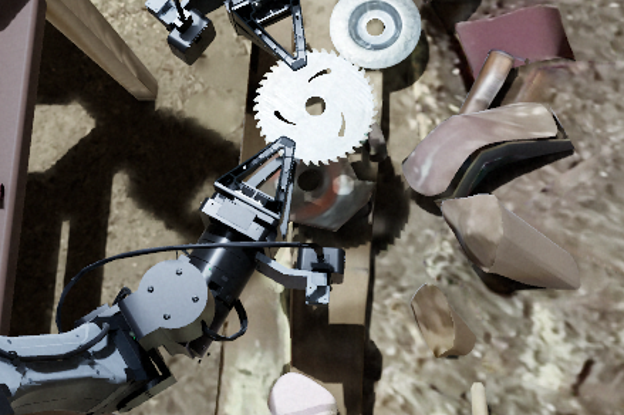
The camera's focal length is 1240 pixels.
### how wide is the brown tapered chunk at [492, 246], more than 9 cm?
No

### Find the distance between the grey grinding disc at [407, 39] and the camera. Report lengths in cm.
Approx. 126.4 cm

### Can you measure the grey grinding disc at [407, 39] to the dusty pink rectangular slab at [512, 34], in cm?
Approx. 12.2 cm

### How far from the camera would you say the pale pink rounded block at [316, 407] is, in cm?
Approx. 114.9 cm

### What's the depth to the brown tapered chunk at [492, 246], in cm?
Approx. 116.9 cm

